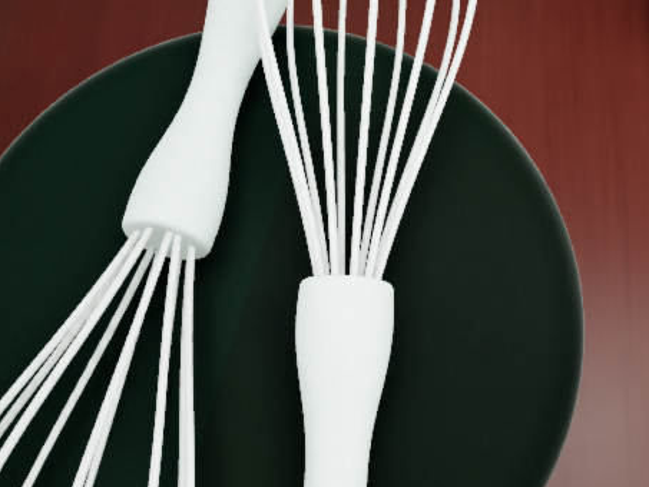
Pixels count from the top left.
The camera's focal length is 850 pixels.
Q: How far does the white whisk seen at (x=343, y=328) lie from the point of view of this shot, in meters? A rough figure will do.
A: Approx. 0.17 meters.
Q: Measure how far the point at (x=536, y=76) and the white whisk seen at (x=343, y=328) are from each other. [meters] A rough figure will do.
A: Approx. 0.32 meters.
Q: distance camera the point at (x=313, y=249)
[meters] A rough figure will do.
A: Approx. 0.18 meters.
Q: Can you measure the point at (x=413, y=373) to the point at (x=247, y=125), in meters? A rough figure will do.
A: Approx. 0.08 meters.
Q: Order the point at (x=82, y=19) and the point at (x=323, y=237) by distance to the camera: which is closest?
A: The point at (x=323, y=237).
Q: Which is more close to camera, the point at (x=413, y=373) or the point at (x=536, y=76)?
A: The point at (x=413, y=373).
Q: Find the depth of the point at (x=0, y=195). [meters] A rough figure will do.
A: Approx. 0.22 meters.
